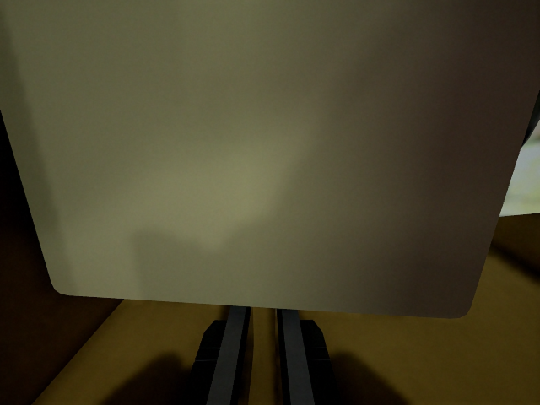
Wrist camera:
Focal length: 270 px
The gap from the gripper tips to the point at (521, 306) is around 122 mm.
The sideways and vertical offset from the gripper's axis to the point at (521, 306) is 116 mm right and 14 mm down.
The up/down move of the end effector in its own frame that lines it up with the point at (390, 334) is 13 mm down.
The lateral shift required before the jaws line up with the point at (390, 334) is 49 mm right.
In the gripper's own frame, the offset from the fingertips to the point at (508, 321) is 103 mm right, 14 mm down and 24 mm forward.
